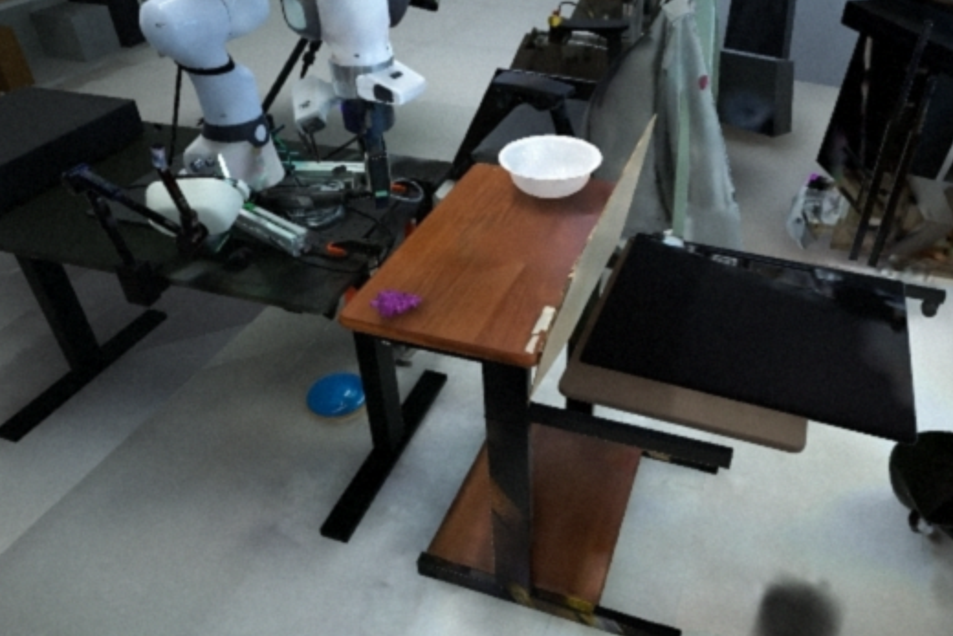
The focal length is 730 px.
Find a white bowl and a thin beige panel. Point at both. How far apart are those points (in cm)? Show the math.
White bowl: at (556, 171), depth: about 156.0 cm
Thin beige panel: at (576, 296), depth: about 117.5 cm
Difference across the image: about 26.7 cm
Depth difference = 156.0 - 117.5 = 38.5 cm
Distance = sqrt(difference across the image^2 + depth difference^2) = sqrt(26.7^2 + 38.5^2) = 46.9 cm
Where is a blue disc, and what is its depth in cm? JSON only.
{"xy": [327, 404], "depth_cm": 202.5}
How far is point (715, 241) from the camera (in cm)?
225.2
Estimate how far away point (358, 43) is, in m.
0.955
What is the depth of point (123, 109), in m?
1.797
